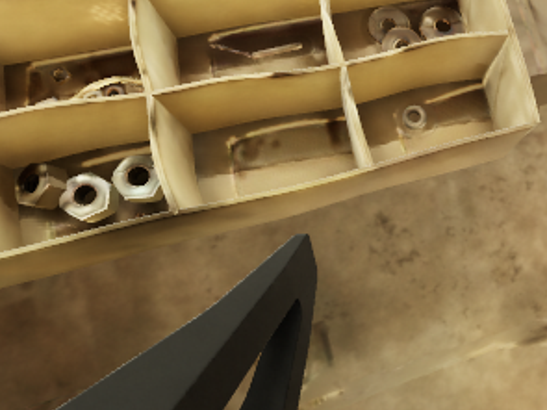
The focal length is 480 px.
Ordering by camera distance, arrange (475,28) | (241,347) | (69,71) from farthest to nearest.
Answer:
(69,71) > (475,28) > (241,347)

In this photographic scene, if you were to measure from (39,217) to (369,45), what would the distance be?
0.144 m

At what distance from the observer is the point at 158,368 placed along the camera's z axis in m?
0.073

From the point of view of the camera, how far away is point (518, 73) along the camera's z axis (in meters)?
0.161

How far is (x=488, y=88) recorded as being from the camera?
0.191m

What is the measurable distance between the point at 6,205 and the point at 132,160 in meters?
0.044

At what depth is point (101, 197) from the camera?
207 mm

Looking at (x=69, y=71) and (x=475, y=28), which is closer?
(x=475, y=28)

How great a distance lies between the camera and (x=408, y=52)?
170mm

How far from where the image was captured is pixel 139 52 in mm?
185

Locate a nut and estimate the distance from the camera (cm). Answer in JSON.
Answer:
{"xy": [127, 186], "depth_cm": 20.6}

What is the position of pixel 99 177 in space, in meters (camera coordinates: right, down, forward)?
(-0.055, -0.010, 0.210)

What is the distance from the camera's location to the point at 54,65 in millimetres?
231

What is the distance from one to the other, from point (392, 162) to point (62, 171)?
0.122 meters

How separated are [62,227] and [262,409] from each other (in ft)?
0.454

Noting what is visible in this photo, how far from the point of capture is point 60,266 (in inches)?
8.01

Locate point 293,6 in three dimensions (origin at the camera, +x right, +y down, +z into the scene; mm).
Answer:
(14, -84, 210)

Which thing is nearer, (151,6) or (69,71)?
(151,6)
